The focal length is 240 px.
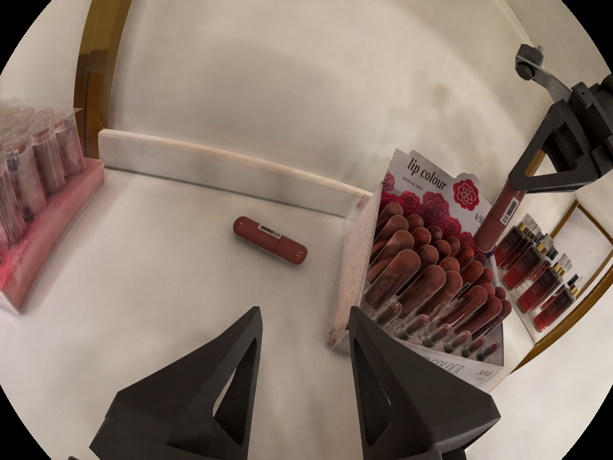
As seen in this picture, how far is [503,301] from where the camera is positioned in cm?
19.3

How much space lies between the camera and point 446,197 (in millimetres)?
263

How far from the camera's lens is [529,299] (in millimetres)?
375

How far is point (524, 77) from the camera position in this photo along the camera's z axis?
0.121 metres

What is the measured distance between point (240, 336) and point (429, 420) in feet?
0.207

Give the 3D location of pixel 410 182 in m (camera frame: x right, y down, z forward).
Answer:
(0.124, -0.057, 0.261)

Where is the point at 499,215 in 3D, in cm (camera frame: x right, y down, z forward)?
(15.9, -1.2, 14.9)

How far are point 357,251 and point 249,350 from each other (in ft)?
0.531

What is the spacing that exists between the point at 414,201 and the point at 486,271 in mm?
133

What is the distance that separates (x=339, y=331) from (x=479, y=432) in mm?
149

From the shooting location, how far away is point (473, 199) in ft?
0.866

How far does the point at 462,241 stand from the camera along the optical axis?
278 mm

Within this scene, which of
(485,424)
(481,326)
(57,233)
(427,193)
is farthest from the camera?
(427,193)

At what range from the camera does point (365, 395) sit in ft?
0.249

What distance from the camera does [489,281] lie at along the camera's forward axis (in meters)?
0.231

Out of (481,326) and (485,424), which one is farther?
(481,326)

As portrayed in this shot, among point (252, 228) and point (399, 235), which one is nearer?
point (399, 235)
